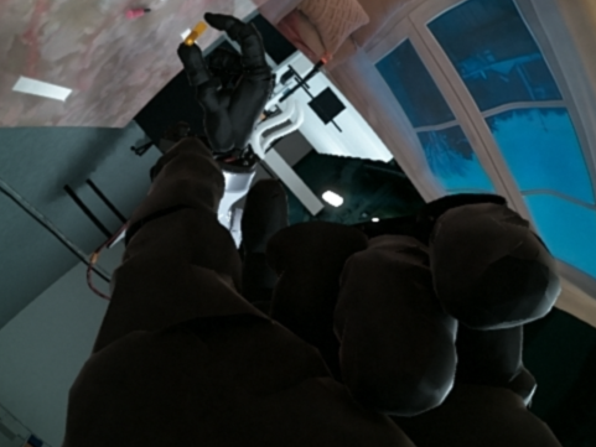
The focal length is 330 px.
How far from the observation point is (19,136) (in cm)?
131.8

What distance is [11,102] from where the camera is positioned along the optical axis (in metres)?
0.276

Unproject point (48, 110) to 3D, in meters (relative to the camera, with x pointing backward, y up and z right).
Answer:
(-0.371, 0.170, -0.371)

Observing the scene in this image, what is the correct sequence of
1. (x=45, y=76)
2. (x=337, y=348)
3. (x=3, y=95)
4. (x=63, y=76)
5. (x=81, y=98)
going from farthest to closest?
(x=81, y=98)
(x=63, y=76)
(x=45, y=76)
(x=3, y=95)
(x=337, y=348)

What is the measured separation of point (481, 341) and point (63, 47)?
46.6 centimetres

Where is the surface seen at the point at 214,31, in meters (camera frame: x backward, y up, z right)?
(-0.648, 0.440, -0.190)

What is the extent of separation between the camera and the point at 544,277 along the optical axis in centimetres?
2.7

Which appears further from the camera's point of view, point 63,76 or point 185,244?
point 63,76

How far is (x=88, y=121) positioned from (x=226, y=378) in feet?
2.182

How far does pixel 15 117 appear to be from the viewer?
30.5cm

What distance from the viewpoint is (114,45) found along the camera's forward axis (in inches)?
15.17

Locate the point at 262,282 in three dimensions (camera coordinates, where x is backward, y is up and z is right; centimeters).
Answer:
(-12.4, -2.3, -1.4)

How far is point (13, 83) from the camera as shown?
0.254 metres

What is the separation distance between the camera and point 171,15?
440 mm

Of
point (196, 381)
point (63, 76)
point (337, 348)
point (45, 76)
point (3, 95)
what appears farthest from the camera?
point (63, 76)

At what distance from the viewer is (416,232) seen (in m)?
0.070

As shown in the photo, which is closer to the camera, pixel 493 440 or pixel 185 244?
pixel 493 440

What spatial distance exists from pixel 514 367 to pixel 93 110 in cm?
66.7

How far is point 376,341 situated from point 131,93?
0.721 m

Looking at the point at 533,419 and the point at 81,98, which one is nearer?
the point at 533,419

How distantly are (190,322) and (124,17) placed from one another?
18.79 inches

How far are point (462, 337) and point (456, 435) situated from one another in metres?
0.028

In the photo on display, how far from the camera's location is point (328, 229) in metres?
0.063
